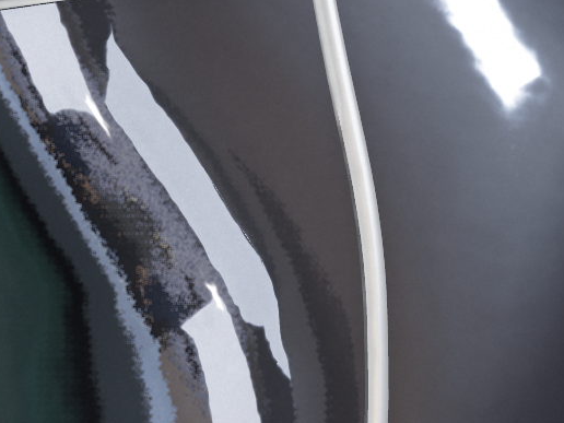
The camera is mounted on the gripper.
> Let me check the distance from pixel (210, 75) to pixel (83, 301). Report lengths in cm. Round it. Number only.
3
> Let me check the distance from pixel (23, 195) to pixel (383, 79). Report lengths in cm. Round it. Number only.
4
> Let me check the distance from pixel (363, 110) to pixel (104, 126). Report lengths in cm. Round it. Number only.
3
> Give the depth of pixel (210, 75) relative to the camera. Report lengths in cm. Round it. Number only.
9
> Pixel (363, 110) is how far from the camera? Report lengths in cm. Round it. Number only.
10
